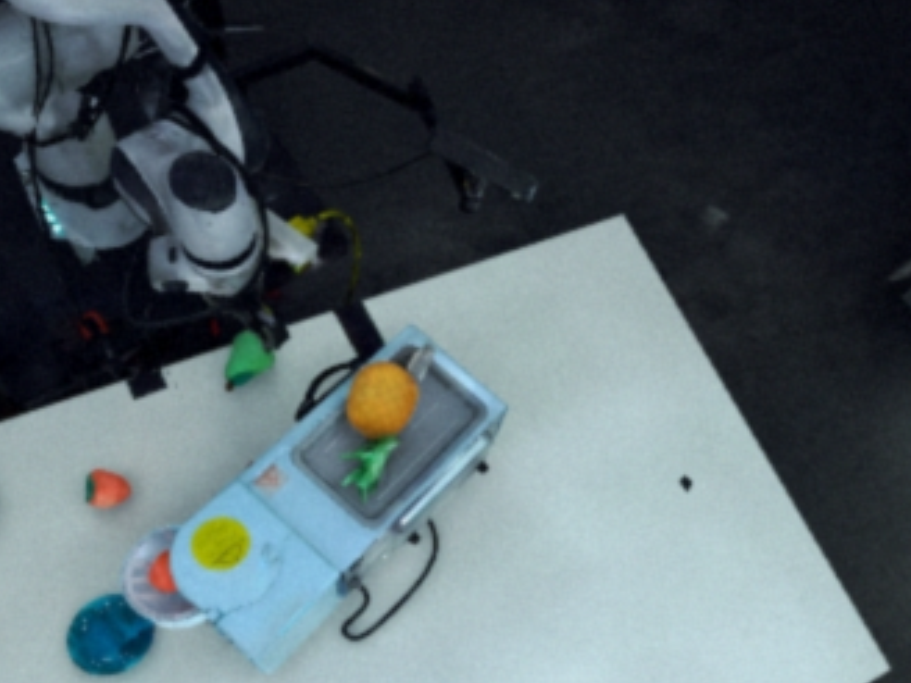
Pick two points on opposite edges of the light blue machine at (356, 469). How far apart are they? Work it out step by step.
True size ≈ 44.6 cm
Edges: (209, 621), (460, 364)
Size in the image = √((460 − 209)² + (621 − 364)²) = 359 px
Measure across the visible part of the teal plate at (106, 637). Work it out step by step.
True size ≈ 10.2 cm
Edges: (80, 609), (134, 663)
Size in the image = √((134 − 80)² + (663 − 609)²) = 76 px
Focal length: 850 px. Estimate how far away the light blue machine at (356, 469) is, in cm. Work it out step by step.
Distance from the camera = focal length × true size ÷ size in the image = 850 × 44.6 ÷ 359 = 105.6 cm
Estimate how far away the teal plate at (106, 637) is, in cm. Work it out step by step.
Distance from the camera = focal length × true size ÷ size in the image = 850 × 10.2 ÷ 76 = 114.1 cm
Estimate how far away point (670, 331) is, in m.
1.50
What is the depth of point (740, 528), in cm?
139.0
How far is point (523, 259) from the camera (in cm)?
148.4
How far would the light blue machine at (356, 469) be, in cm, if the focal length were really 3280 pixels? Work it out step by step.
Distance from the camera = focal length × true size ÷ size in the image = 3280 × 44.6 ÷ 359 = 407.5 cm
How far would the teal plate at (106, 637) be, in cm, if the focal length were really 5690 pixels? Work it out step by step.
Distance from the camera = focal length × true size ÷ size in the image = 5690 × 10.2 ÷ 76 = 763.7 cm
